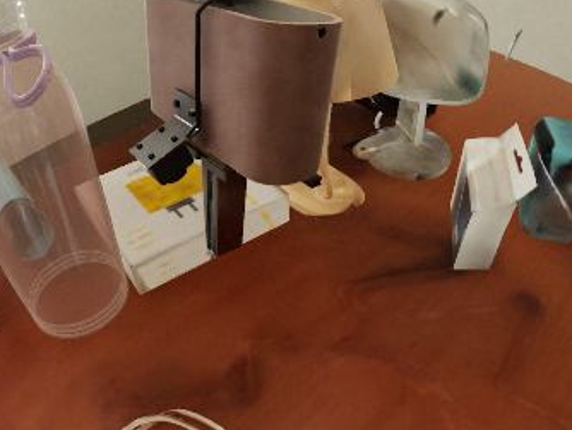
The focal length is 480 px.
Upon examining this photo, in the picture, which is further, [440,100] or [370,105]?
[370,105]

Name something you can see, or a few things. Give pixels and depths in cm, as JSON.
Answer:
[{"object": "teal grey rounded block", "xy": [564, 165], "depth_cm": 32.5}, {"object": "clear plastic bottle", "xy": [21, 184], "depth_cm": 21.4}]

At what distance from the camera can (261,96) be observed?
21.3cm

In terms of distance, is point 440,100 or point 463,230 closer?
point 463,230

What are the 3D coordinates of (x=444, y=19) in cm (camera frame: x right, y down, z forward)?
(11.5, -14.9, 32.6)

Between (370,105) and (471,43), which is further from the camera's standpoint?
(370,105)

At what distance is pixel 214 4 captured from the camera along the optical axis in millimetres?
229

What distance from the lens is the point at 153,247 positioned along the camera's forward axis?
0.319m

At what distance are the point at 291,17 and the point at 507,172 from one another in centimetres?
20.6

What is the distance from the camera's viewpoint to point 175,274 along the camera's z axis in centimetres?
33.3

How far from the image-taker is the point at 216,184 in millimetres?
293

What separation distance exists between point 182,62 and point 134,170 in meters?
0.168

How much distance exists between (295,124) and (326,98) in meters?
0.021

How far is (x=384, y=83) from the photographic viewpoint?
0.312 metres

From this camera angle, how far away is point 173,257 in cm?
32.4

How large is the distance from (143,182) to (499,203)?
27.4cm

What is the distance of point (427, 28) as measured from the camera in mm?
330

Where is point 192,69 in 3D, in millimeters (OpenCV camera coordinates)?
(-50, -80, 250)
